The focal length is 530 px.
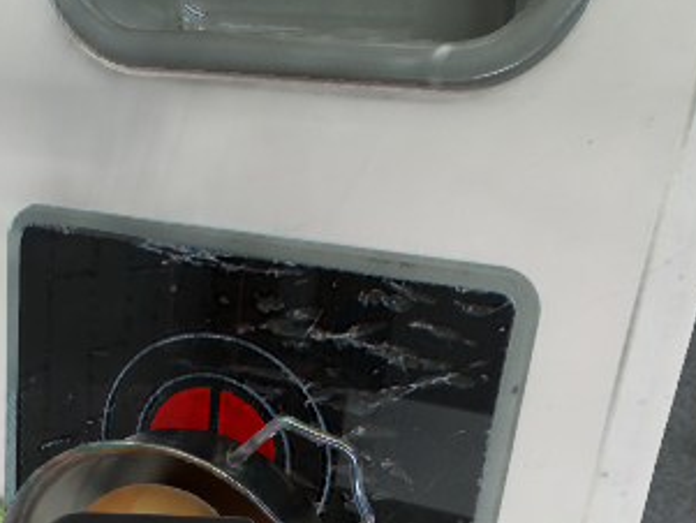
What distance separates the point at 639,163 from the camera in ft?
0.541

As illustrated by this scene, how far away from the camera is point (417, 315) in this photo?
0.174 m

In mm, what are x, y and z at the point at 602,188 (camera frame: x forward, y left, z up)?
(167, -75, 20)

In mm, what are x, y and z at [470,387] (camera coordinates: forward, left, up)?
(172, -39, -42)

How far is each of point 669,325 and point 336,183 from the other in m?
0.112

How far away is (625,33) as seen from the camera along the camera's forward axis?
0.540 ft

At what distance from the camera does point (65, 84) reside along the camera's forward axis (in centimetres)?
19.8

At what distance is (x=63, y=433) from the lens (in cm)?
20.1

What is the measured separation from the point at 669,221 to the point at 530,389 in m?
0.064

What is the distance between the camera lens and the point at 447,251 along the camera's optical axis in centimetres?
17.6

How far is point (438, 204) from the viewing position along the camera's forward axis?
176 mm

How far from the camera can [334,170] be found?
0.181 metres

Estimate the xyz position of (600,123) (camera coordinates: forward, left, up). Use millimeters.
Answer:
(167, -73, 39)

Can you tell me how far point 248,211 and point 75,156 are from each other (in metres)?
0.071

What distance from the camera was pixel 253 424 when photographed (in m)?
0.186

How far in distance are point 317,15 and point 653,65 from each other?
0.446 feet
